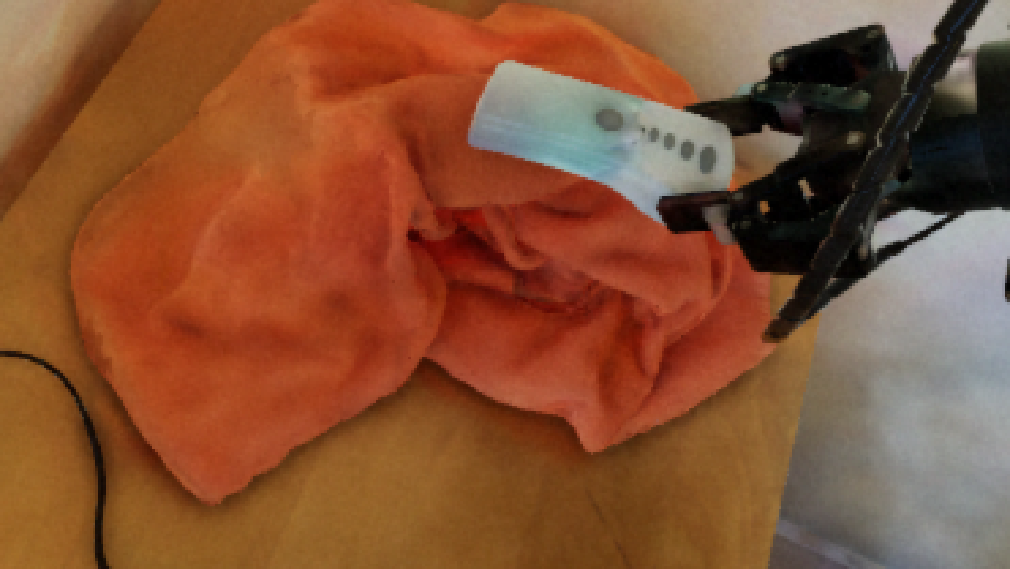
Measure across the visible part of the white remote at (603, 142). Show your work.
Physical size ≈ 4.6 cm
Edges: (591, 179), (620, 93)
Size in pixels = √((620 - 591)² + (179 - 93)²) = 91 px
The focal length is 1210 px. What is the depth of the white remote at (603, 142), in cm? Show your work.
Distance from the camera = focal length · physical size / size in pixels = 1210 · 4.6 / 91 = 61.2 cm
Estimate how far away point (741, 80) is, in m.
0.884
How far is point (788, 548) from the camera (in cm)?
142.3
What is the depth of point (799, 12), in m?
0.818
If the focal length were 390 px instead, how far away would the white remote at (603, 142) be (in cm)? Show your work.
Distance from the camera = focal length · physical size / size in pixels = 390 · 4.6 / 91 = 19.7 cm
